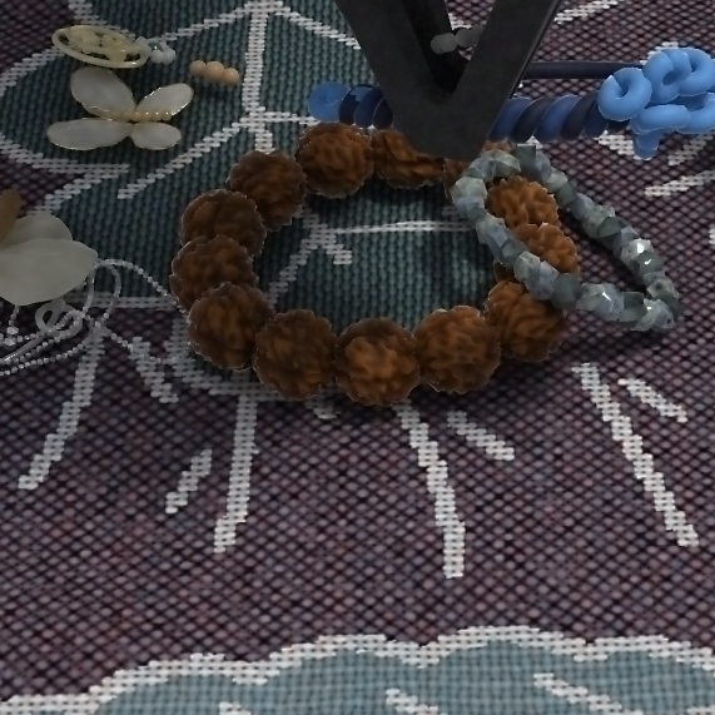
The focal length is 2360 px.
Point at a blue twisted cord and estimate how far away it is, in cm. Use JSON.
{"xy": [668, 87], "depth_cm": 47.9}
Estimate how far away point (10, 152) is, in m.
0.615
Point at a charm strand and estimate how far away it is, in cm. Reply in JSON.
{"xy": [155, 53], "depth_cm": 63.0}
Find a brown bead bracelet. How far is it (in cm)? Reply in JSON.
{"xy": [297, 344], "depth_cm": 53.6}
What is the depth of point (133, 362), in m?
0.556
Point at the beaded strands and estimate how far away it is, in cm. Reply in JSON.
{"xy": [70, 314], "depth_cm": 54.7}
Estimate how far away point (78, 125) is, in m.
0.609
